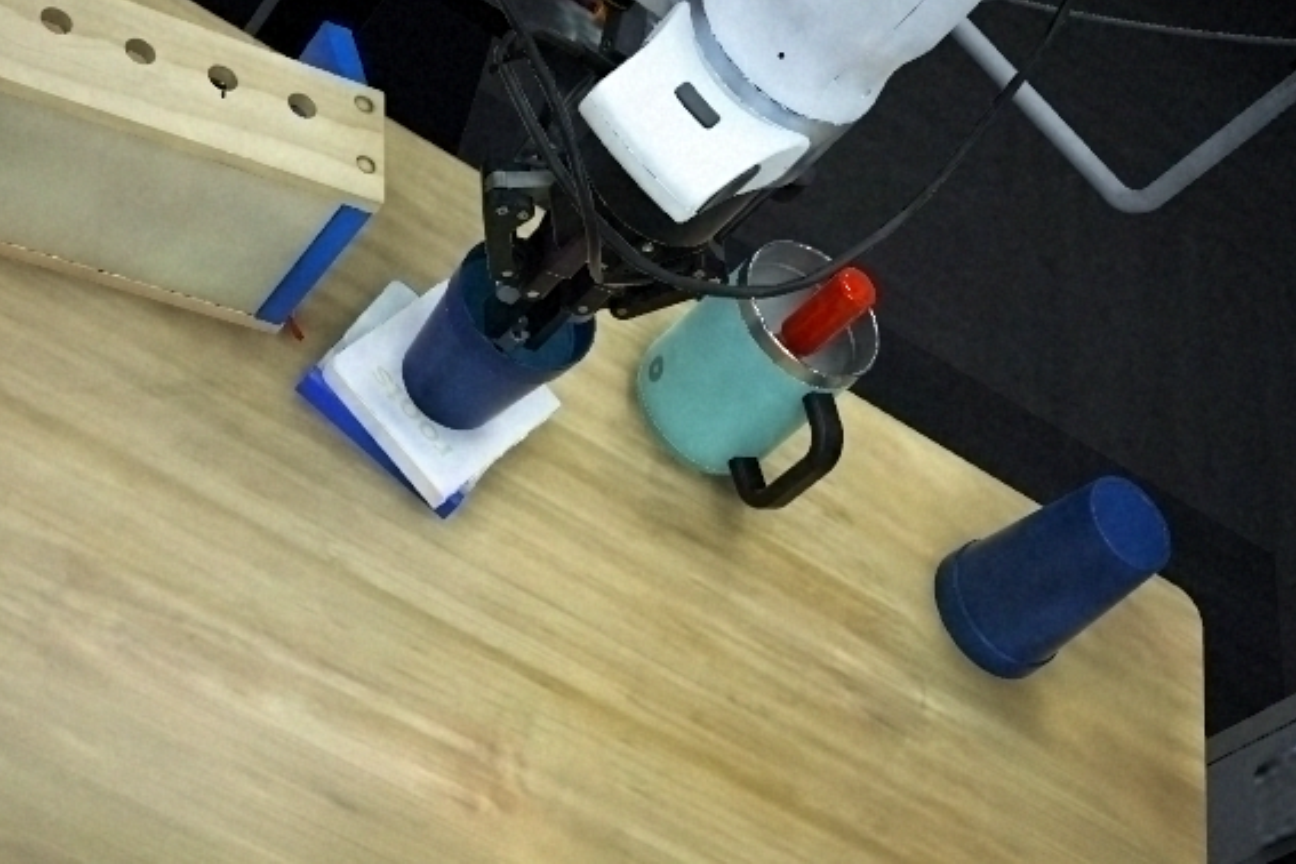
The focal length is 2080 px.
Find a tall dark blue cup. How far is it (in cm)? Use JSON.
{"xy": [1048, 590], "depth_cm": 115.9}
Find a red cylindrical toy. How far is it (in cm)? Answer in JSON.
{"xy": [830, 300], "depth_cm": 109.3}
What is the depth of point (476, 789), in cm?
97.7
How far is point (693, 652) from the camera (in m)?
1.094
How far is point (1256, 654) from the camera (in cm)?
271.1
